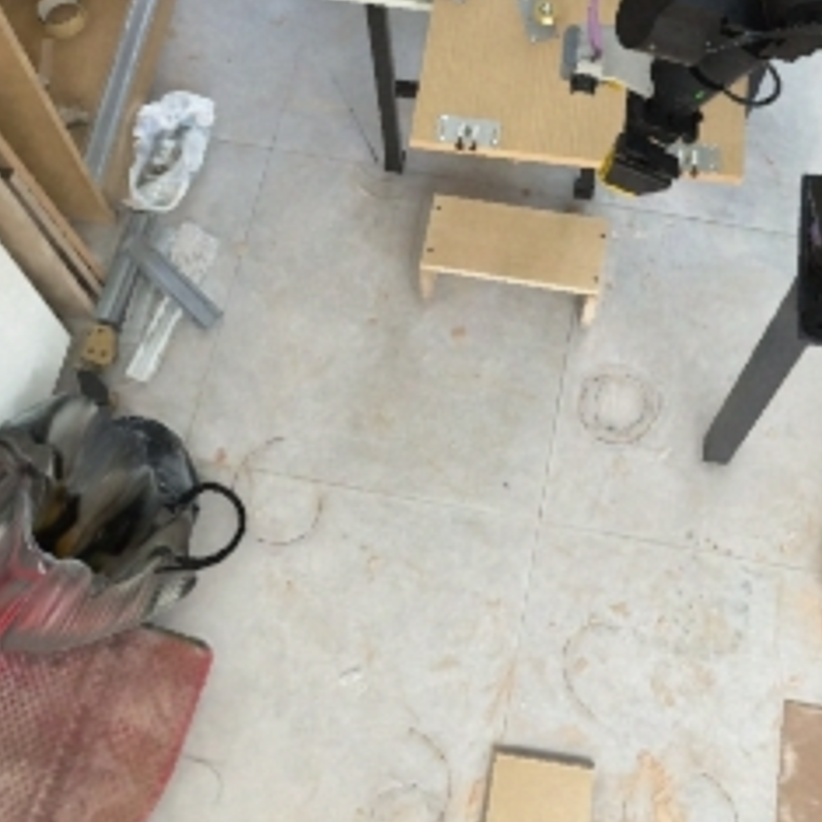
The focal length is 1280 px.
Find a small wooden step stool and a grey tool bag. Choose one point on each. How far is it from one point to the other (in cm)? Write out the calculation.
Small wooden step stool: pixel (571, 267), depth: about 212.8 cm
Grey tool bag: pixel (124, 508), depth: about 199.2 cm
Gap across the image: about 80.2 cm
Depth gap = 212.8 - 199.2 = 13.6 cm
Total distance = sqrt(gap across the image^2 + depth gap^2) = sqrt(80.2^2 + 13.6^2) = 81.3 cm
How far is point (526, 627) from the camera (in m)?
2.013
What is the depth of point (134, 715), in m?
1.945
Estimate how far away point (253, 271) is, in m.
2.265
